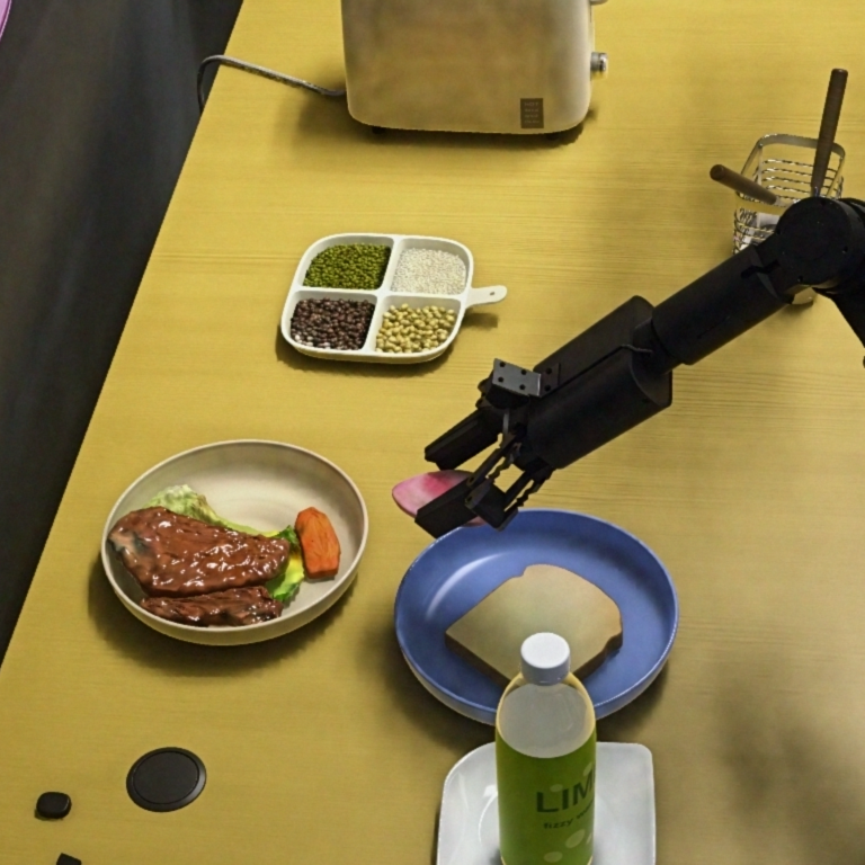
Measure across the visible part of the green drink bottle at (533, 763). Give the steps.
Actual size: about 6.3 cm
Opposite edges: (495, 763), (595, 763)
Size in the image = 595 - 495 = 100 px
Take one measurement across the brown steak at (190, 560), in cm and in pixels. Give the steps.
Actual size: about 13.1 cm
Opposite edges: (107, 538), (268, 581)
Size in the image = sqrt((268 - 107)^2 + (581 - 538)^2) = 167 px
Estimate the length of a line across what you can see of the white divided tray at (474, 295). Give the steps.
Actual size: about 17.9 cm
Opposite edges: (288, 293), (489, 304)
Size in the image = sqrt((489 - 288)^2 + (304 - 293)^2) = 201 px
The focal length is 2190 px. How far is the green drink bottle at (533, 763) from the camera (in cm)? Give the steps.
Distance from the camera = focal length * actual size / size in the image = 2190 * 6.3 / 100 = 138.0 cm
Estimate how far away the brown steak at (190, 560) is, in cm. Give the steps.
Distance from the camera = focal length * actual size / size in the image = 2190 * 13.1 / 167 = 171.8 cm
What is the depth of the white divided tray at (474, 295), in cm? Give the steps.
Distance from the camera = focal length * actual size / size in the image = 2190 * 17.9 / 201 = 195.0 cm
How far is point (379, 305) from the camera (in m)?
1.90
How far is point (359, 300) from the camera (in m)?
1.92
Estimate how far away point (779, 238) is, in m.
1.41
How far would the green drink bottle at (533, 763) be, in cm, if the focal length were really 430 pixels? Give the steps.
Distance from the camera = focal length * actual size / size in the image = 430 * 6.3 / 100 = 27.1 cm
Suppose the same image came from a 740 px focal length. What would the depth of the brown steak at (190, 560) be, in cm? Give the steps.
Distance from the camera = focal length * actual size / size in the image = 740 * 13.1 / 167 = 58.0 cm
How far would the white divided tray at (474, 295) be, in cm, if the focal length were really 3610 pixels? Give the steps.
Distance from the camera = focal length * actual size / size in the image = 3610 * 17.9 / 201 = 321.5 cm
